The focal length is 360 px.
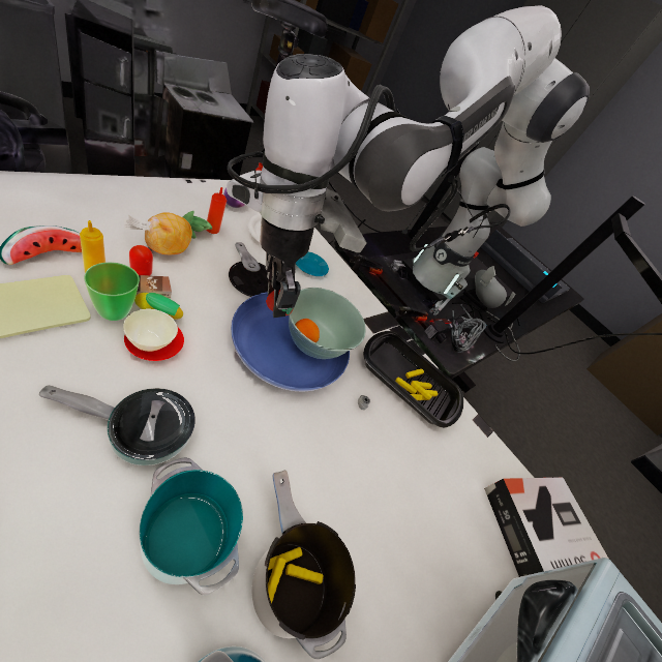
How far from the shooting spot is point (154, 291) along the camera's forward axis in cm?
68.0

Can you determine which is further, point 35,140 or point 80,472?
point 35,140

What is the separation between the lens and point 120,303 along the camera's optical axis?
589mm

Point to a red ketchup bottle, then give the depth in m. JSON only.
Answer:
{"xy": [215, 213], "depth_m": 0.849}

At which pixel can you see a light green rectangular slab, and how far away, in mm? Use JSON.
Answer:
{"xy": [19, 300], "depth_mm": 575}

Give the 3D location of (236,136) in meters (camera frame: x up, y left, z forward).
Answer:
(1.137, 0.552, 2.073)

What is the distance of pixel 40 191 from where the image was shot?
75.5 cm

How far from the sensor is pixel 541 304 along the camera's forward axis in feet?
4.85

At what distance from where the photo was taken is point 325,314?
0.79 meters

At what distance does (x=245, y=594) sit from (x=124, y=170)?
2031mm

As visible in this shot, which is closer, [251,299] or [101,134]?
[251,299]

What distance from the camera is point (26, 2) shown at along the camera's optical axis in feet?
4.32

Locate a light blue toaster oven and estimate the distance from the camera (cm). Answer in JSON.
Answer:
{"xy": [557, 603], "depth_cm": 41.1}

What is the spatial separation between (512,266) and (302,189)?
1.41 m

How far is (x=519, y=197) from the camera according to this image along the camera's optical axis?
861mm

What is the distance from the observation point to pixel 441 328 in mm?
1019

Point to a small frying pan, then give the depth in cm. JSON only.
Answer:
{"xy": [99, 410], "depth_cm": 50.1}

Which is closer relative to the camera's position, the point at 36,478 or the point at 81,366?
the point at 36,478

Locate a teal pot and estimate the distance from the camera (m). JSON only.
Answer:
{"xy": [172, 550], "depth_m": 0.450}

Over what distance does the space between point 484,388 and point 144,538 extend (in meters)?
2.09

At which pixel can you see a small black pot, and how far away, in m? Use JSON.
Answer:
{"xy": [303, 610], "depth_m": 0.463}

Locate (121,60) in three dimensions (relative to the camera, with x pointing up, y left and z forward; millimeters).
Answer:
(1107, 857, 1455)
